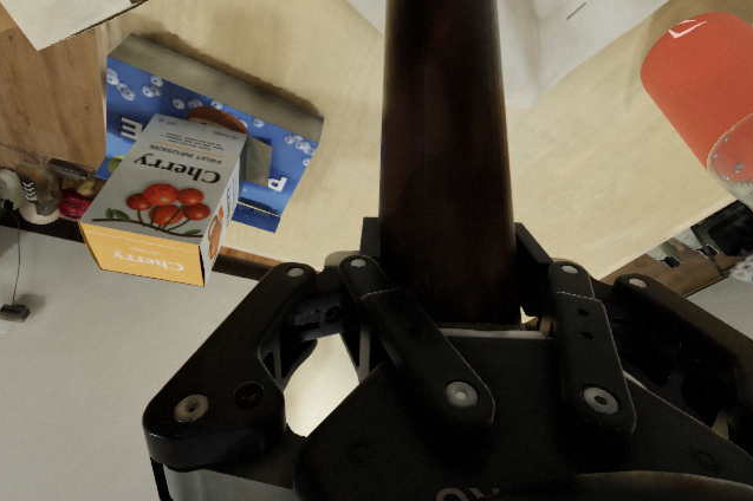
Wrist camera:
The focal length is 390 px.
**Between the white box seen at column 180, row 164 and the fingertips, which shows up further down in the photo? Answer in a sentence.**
The fingertips are further down in the photo.

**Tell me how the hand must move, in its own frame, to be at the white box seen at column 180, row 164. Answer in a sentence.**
The hand-frame displacement from the fingertips to the white box seen at column 180, row 164 is 200 millimeters to the left, 16 millimeters down and 177 millimeters forward.

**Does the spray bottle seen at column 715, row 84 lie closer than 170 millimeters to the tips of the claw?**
no

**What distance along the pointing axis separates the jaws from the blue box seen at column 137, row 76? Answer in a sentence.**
Measured along the approach axis, the fingertips are short of the blue box seen at column 137, row 76 by 209 millimeters.

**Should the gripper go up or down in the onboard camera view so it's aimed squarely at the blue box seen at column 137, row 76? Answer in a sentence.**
Aiming the end effector at the blue box seen at column 137, row 76 requires, in the camera image, a move up.

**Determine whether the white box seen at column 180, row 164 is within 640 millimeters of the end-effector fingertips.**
yes

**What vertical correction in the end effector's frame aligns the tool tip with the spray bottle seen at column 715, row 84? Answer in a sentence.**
For the arm to point straight at the spray bottle seen at column 715, row 84, its up/down shift in the end effector's frame is 53 millimeters up.

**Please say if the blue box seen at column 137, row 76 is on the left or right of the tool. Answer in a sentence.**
With respect to the fingers, the blue box seen at column 137, row 76 is located on the left.

